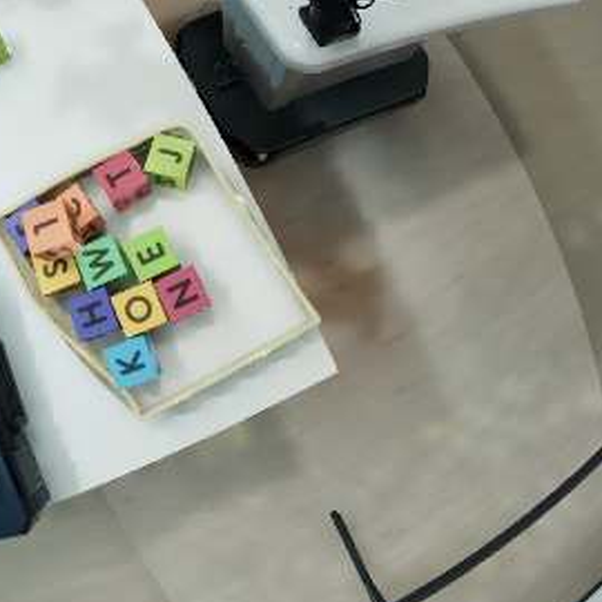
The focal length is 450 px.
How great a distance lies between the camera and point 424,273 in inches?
55.77

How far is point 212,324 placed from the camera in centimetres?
53.6

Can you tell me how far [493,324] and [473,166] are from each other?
54.7cm

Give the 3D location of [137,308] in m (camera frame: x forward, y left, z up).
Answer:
(0.471, 0.179, -0.008)

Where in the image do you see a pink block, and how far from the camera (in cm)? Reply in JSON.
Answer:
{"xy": [175, 290], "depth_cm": 48.1}

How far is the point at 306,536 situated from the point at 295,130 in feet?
3.999

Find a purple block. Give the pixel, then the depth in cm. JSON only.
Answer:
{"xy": [88, 324], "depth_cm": 45.9}

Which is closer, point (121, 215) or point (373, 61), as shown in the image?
point (121, 215)

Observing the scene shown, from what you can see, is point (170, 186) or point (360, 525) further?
point (360, 525)

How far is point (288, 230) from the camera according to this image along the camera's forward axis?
4.360 feet

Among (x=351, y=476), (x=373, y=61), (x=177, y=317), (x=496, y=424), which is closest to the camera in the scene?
(x=177, y=317)

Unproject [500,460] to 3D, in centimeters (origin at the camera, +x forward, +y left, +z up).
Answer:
(145.5, -73.6, -55.2)

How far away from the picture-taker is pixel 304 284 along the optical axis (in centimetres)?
133.0

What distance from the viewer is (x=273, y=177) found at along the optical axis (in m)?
1.329

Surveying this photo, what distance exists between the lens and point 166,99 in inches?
21.25

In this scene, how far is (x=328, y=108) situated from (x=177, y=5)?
67.8cm

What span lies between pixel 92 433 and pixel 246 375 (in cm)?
20.7

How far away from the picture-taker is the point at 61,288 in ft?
1.497

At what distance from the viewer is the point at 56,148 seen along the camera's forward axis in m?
0.506
